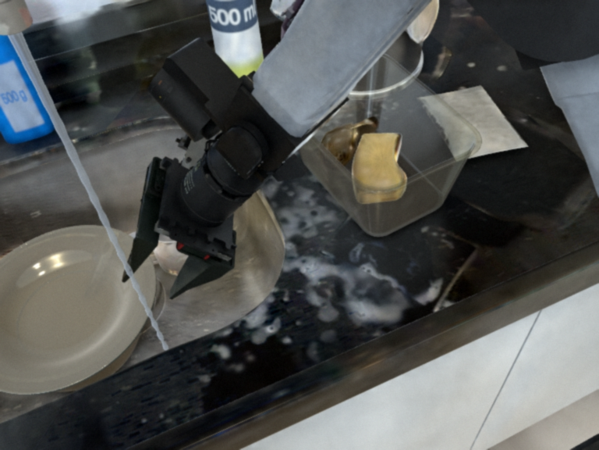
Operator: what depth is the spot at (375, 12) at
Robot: Along the camera's viewing axis, the spot at (375, 12) is 28.9 centimeters out.
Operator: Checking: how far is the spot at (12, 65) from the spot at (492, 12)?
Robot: From the spot at (12, 65) to the spot at (492, 12) it is 56.9 centimeters.
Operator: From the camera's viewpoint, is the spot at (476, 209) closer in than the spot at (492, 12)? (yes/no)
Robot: no
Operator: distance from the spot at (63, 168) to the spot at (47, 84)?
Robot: The vector from the spot at (63, 168) to the spot at (47, 84) has a length of 11.2 centimeters.
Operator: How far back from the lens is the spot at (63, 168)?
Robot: The distance from the camera to the spot at (63, 168) comes out to 71.1 centimeters.
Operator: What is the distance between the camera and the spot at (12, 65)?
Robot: Along the camera's viewing axis, the spot at (12, 65) is 62.1 centimeters out.
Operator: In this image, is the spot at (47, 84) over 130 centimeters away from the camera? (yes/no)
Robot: no
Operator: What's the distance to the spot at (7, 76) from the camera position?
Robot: By my estimate, the spot at (7, 76) is 62.6 centimeters from the camera.
